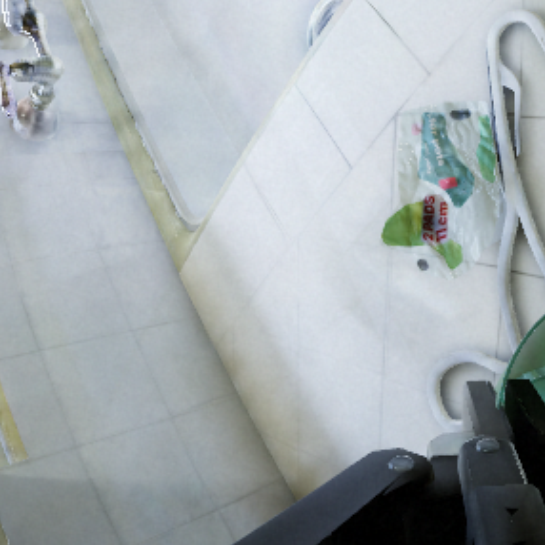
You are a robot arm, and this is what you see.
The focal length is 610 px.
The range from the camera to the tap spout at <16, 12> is 27.9 inches.
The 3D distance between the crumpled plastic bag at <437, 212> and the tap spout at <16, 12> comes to 24.5 inches.
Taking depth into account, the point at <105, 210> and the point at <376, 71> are 16.1 inches apart.
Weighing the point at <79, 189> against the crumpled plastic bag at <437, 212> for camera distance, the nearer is the crumpled plastic bag at <437, 212>.
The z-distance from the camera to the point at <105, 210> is 29.4 inches.
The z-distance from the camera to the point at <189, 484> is 22.7 inches.
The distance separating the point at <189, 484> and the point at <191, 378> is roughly 4.8 inches.
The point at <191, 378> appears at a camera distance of 25.8 inches.
